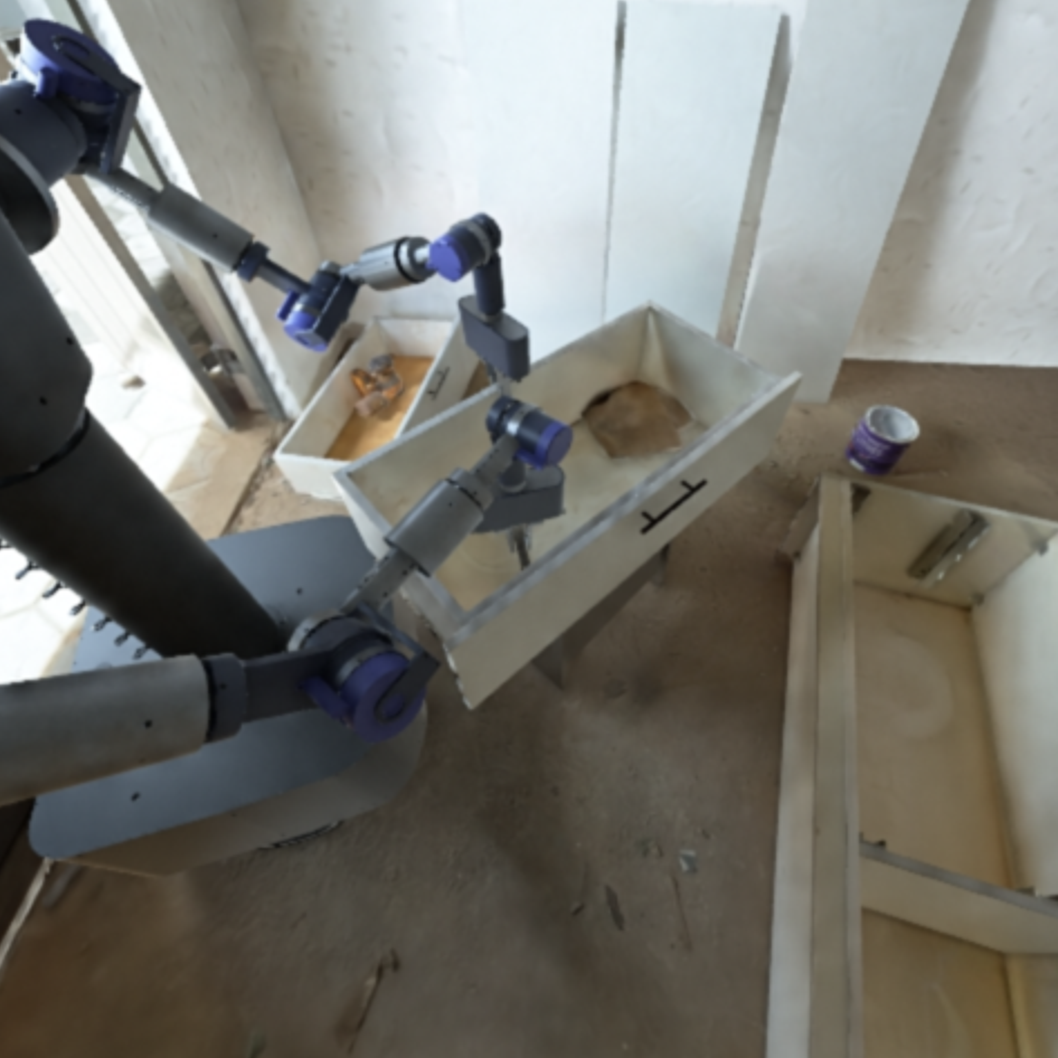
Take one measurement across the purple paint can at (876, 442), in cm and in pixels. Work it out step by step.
Physical span ~ 24.8 cm
Opposite edges: (858, 469), (900, 409)
Apparent span = sqrt((900 - 858)**2 + (469 - 409)**2) = 73 px
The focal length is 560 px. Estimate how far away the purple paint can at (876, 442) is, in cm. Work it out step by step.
Distance = focal length * physical span / apparent span = 560 * 24.8 / 73 = 190.2 cm
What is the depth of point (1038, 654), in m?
1.319
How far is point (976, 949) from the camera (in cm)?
114.5
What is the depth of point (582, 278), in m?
1.970
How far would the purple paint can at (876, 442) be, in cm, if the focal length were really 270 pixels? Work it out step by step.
Distance = focal length * physical span / apparent span = 270 * 24.8 / 73 = 91.7 cm
